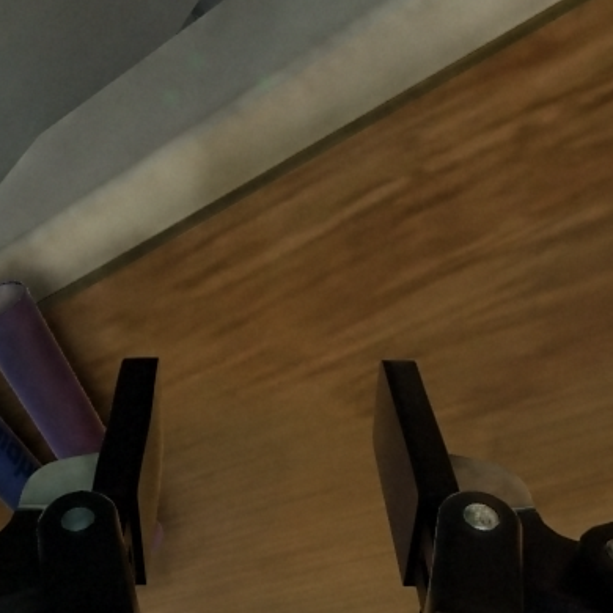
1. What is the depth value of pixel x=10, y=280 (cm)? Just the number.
23.6
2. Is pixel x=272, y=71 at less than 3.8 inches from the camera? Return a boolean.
False
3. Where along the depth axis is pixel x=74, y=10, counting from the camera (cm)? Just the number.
42.5
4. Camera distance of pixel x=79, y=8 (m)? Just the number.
0.430
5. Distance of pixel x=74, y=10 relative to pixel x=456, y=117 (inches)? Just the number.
12.5
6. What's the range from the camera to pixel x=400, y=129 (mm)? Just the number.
183
